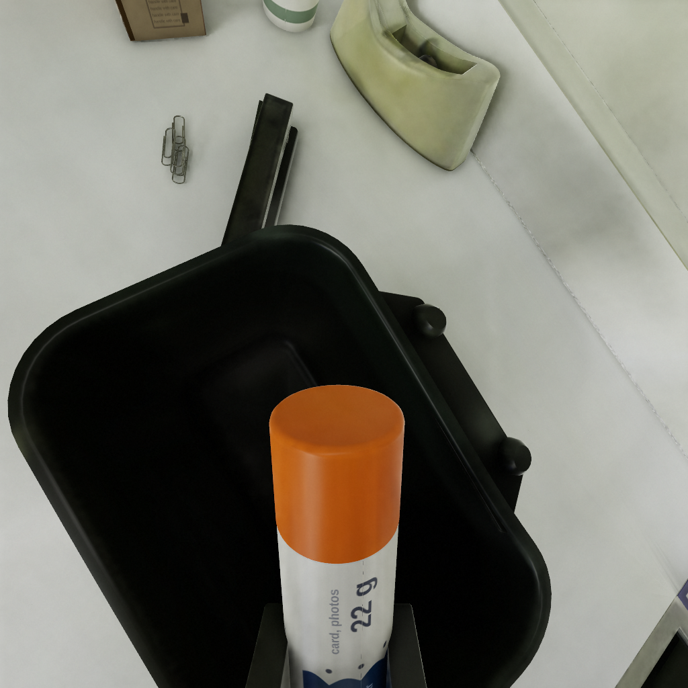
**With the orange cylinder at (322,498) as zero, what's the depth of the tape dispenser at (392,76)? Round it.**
The camera's distance to the tape dispenser at (392,76) is greater than its distance to the orange cylinder at (322,498) by 25 cm.

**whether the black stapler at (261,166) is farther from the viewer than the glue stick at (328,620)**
Yes.

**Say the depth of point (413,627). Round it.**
Point (413,627) appears at a camera distance of 8 cm.

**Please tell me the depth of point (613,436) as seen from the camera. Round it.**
Seen from the camera, point (613,436) lies at a depth of 35 cm.

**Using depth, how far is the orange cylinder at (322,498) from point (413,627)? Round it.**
From the orange cylinder at (322,498) to point (413,627) it is 5 cm.

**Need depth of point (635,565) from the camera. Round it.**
Point (635,565) has a depth from the camera of 34 cm.

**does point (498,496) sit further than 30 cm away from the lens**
No.

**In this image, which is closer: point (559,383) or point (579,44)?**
The nearer to the camera, of point (559,383) and point (579,44), is point (579,44).

